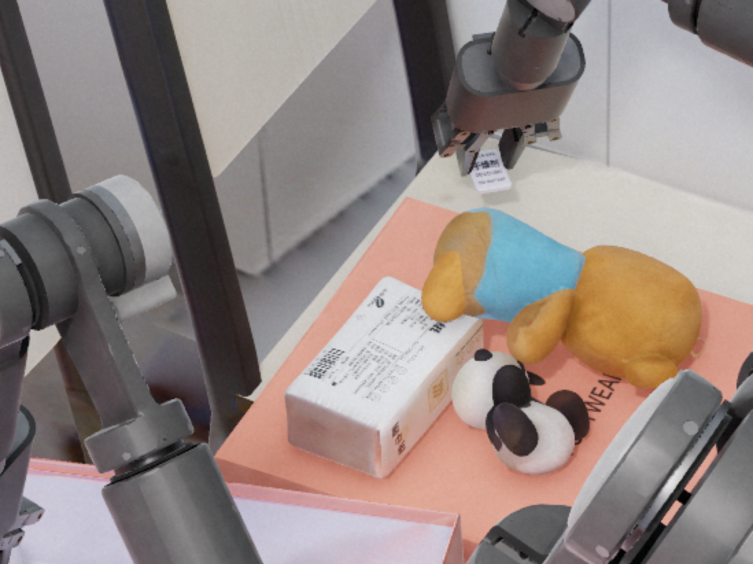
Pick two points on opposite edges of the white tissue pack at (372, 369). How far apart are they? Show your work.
Physical size ≈ 9.3 cm
Endpoints: (333, 336), (433, 422)
Size in the image = sqrt((433 - 333)^2 + (422 - 336)^2) = 132 px
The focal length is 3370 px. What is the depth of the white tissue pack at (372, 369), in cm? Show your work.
Distance = focal length * physical size / size in the image = 3370 * 9.3 / 132 = 237.4 cm
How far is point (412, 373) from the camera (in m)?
2.366
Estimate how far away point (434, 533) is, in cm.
225.6
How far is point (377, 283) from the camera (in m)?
2.434
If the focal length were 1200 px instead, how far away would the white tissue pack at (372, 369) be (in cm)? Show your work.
Distance = focal length * physical size / size in the image = 1200 * 9.3 / 132 = 84.5 cm
